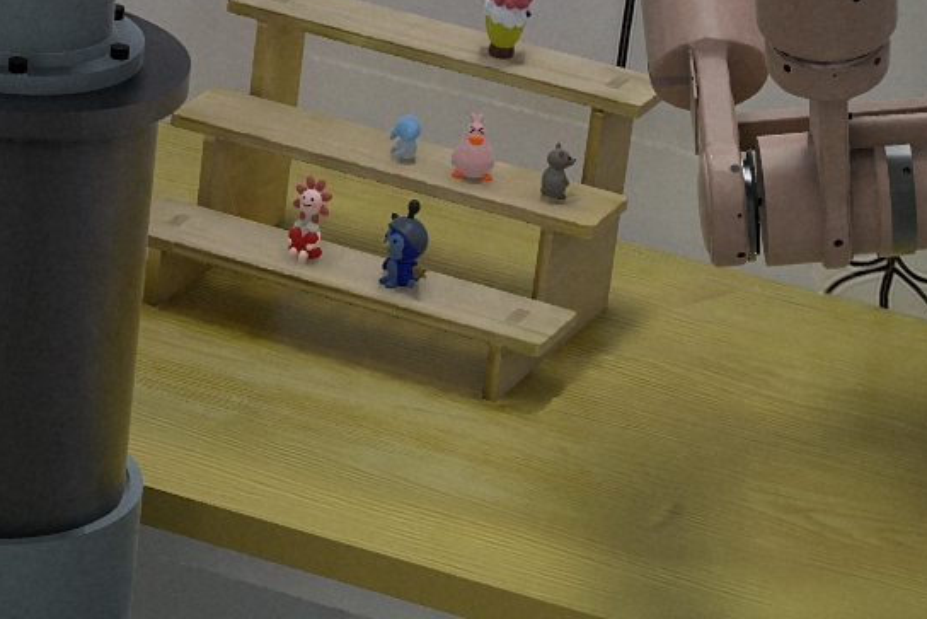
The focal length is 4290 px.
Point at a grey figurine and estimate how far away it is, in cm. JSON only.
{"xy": [558, 157], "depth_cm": 269.0}
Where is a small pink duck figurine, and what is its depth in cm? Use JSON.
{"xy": [479, 156], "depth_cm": 270.9}
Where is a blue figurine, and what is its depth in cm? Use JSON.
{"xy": [403, 253], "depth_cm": 267.0}
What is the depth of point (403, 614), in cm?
249.9
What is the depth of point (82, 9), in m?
2.185
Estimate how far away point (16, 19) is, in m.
2.171
